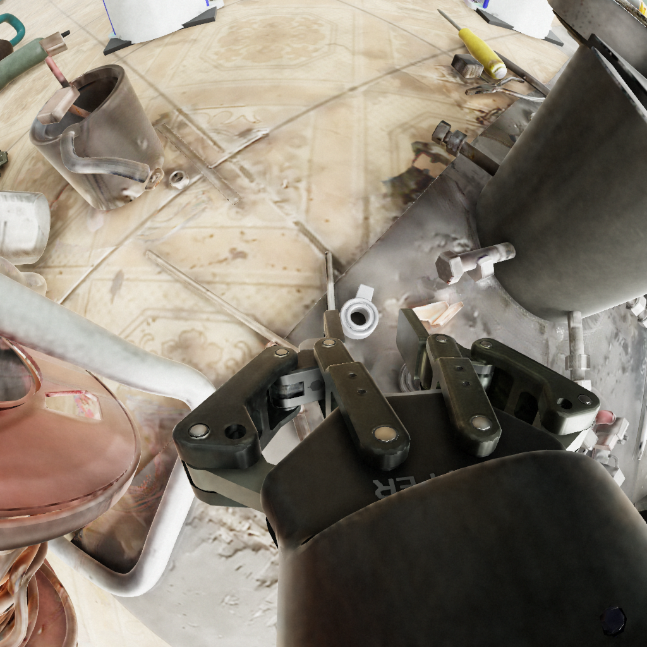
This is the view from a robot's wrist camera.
### Is the dark grey cylinder @ (539, 241) or is point (56, 219) the farther one from the camera?
A. point (56, 219)
B. the dark grey cylinder @ (539, 241)
A. point (56, 219)

### depth from camera for the long thin metal rod @ (222, 304)
A. 13.5 cm
B. 9.1 cm
C. 20.2 cm
C. 20.2 cm

### Which one is more distant from the lens: point (87, 363) or the cream angled bracket @ (435, 313)?
A. the cream angled bracket @ (435, 313)
B. point (87, 363)
A. the cream angled bracket @ (435, 313)

### So how far away from us is point (600, 275) in this picture?
A. 23.3 cm
B. 40.8 cm
C. 13.3 cm
D. 7.6 cm
C. 13.3 cm

### Distance of point (492, 150) from the lens?
A. 24.4 cm
B. 11.1 cm
A. 24.4 cm

